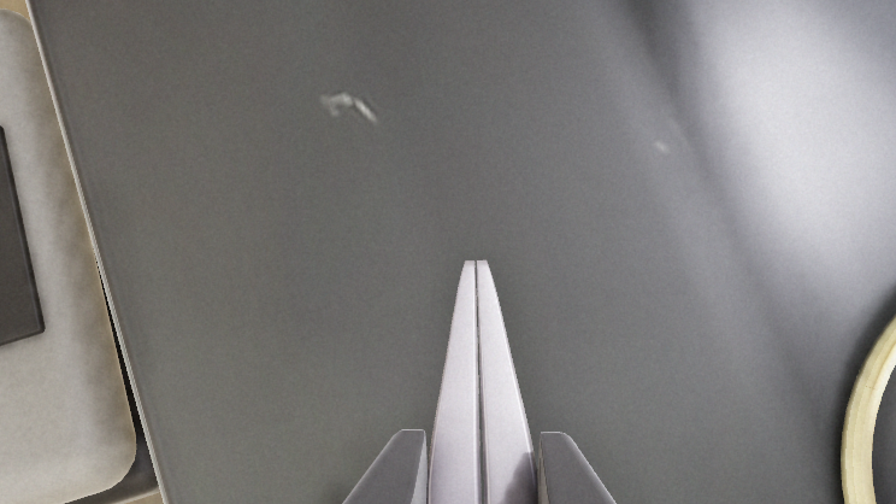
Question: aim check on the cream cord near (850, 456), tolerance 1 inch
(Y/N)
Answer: N

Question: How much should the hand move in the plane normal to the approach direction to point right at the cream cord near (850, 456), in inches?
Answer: 2.3 right; 1.3 down

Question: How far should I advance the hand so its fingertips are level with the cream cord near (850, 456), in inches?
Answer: 1.6

